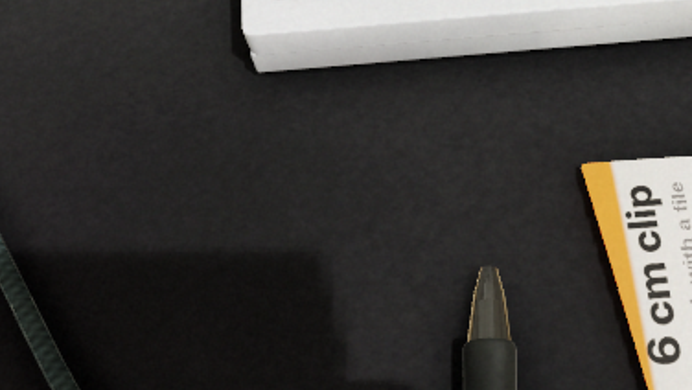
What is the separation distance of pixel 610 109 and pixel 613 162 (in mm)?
17

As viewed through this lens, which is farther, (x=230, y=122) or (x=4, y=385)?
(x=230, y=122)

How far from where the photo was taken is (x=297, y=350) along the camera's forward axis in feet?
0.626

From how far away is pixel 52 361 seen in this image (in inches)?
7.54

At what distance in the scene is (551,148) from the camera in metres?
0.204

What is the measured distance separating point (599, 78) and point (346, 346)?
0.295 feet

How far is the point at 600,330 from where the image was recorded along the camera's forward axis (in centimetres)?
18.3

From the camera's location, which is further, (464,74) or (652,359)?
(464,74)

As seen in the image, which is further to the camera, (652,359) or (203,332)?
(203,332)

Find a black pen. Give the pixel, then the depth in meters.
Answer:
(488, 339), 0.174 meters

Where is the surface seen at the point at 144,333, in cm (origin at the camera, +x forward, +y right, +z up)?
(19.8, -4.4, -3.1)

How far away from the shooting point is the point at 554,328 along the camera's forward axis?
7.26 inches

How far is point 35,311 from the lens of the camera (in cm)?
19.8

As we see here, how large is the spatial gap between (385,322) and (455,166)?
0.136 feet

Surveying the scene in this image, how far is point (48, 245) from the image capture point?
0.211m

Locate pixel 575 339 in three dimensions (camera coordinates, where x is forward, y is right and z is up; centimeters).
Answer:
(18.3, 4.9, -3.1)

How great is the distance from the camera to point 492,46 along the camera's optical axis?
8.31 inches

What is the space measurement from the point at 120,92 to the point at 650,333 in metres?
0.141
